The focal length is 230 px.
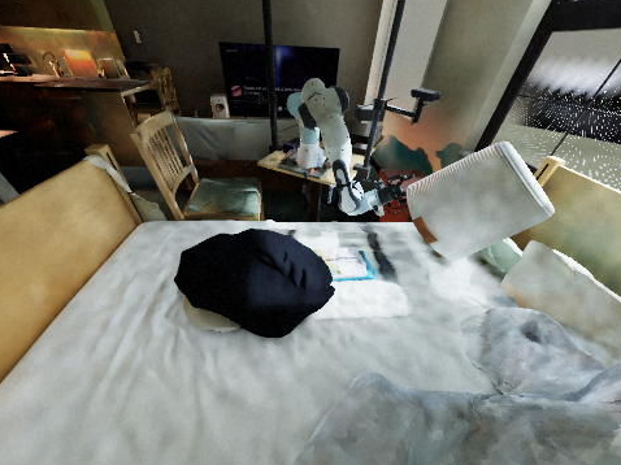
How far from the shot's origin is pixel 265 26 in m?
1.224

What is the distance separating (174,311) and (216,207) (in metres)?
0.683

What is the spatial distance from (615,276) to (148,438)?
165.7cm

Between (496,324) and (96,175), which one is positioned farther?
(96,175)

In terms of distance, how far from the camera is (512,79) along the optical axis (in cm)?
150.4

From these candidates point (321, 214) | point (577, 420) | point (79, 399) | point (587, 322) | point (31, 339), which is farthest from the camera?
point (321, 214)

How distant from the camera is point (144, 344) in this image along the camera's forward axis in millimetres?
686

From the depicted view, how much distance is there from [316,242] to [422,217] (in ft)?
1.547

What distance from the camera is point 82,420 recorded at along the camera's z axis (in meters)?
0.543

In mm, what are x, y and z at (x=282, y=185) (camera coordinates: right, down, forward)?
(-343, -563, 2699)

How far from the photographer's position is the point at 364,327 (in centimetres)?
79.1

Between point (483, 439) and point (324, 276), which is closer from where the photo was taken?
point (483, 439)

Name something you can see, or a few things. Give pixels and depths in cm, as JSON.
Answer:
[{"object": "black cloth", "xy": [238, 268], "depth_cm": 80.4}, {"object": "large white cylinder", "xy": [486, 194], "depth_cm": 80.4}, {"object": "wooden chair", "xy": [242, 199], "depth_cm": 139.3}]

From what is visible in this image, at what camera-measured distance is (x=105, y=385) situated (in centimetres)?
59.9

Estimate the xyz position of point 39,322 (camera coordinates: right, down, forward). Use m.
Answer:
(-0.890, 0.296, 0.718)

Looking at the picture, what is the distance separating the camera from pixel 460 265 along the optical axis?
3.406ft

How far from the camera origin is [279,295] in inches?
29.98

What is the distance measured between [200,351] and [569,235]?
1.601 m
